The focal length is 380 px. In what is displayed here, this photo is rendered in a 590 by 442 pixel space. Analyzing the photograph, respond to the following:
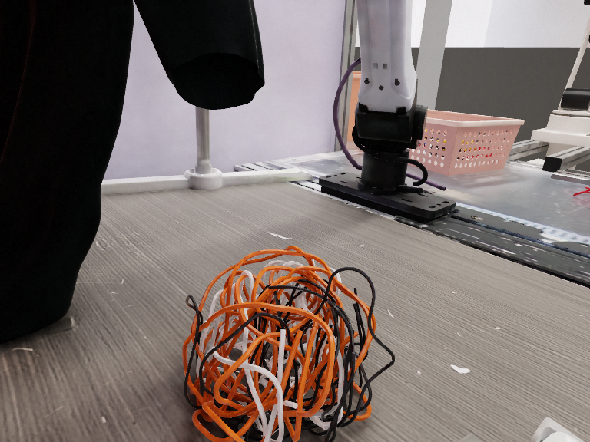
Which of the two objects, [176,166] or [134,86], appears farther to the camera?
[176,166]

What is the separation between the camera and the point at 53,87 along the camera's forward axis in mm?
245

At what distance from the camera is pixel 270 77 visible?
2.446 ft

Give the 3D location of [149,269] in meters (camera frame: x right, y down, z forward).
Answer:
(-0.130, 0.044, 0.338)

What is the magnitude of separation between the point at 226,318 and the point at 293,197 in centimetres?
37.0

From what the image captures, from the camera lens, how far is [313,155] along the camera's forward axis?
2.797 ft

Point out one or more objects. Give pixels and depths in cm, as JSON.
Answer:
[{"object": "white cable", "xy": [273, 378], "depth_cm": 16.2}, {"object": "orange cable", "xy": [227, 374], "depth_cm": 15.4}, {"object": "black cable", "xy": [347, 361], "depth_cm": 16.8}]

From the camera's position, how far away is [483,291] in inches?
12.81

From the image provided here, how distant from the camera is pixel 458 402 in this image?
8.29 inches

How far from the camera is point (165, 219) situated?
45.6cm

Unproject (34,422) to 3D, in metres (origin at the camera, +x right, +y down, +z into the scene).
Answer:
(-0.130, 0.100, 0.188)

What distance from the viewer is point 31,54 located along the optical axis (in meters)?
0.248

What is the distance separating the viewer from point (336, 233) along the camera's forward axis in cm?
43.4

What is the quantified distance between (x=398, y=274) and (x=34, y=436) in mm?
281

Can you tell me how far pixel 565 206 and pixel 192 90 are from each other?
0.569 m

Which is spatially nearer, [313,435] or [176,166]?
[313,435]

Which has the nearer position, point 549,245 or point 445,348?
point 445,348

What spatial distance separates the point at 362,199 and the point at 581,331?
1.011ft
